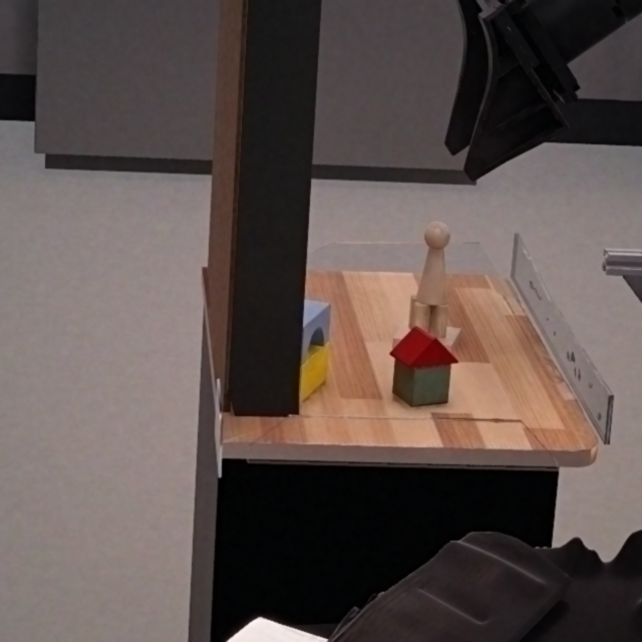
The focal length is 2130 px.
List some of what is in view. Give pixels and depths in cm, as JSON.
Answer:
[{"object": "red triangular roof block", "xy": [416, 345], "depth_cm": 146.5}, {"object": "green block", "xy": [409, 387], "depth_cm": 146.6}]

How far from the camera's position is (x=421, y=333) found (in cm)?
147.0

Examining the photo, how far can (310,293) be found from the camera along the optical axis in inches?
67.18

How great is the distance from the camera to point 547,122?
1.51 meters

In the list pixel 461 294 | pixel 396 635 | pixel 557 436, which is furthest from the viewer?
pixel 461 294

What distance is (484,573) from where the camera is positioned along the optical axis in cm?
123.3

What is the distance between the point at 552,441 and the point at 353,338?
23.3 cm

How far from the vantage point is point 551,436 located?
143.3cm

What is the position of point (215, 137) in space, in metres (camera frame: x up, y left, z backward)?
(0.145, 0.084, -1.692)

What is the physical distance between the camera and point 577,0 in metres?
1.50

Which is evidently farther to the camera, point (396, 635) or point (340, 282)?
point (340, 282)

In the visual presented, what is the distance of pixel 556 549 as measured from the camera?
4.260 ft

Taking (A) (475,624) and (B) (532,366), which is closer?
(A) (475,624)

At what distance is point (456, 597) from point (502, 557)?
6.2 cm

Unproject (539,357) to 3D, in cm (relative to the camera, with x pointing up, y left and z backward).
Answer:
(-2.7, -16.3, -158.9)

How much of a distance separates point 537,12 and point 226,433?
1.246 feet

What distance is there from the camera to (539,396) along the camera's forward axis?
1.51 metres

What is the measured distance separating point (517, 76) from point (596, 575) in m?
0.39
